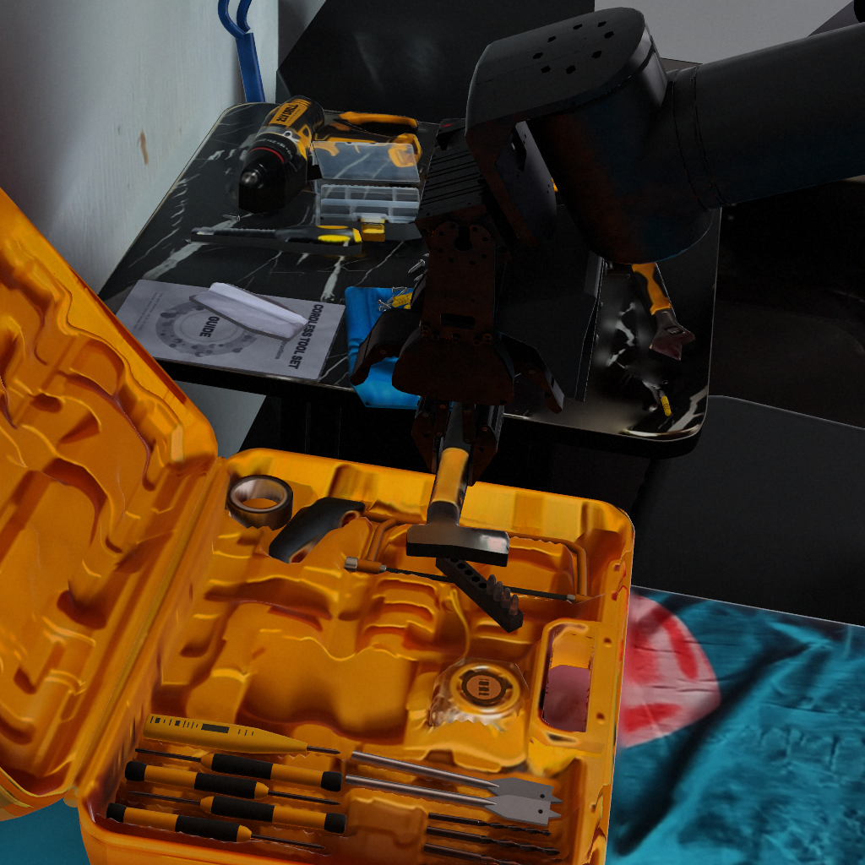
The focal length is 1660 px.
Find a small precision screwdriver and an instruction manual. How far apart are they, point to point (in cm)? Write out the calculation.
Small precision screwdriver: at (319, 821), depth ~ 93.0 cm
Instruction manual: at (231, 345), depth ~ 135.1 cm
Offset in the image plane ~ 30.7 cm
Depth offset = 135.1 - 93.0 = 42.1 cm
Straight-line distance = sqrt(offset in the image plane**2 + depth offset**2) = sqrt(30.7**2 + 42.1**2) = 52.1 cm
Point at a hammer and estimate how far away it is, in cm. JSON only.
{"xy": [432, 536], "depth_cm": 102.6}
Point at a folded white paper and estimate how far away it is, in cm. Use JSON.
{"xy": [262, 318], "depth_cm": 137.7}
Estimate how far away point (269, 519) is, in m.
1.130
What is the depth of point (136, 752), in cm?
97.0
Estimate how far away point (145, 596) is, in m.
1.021
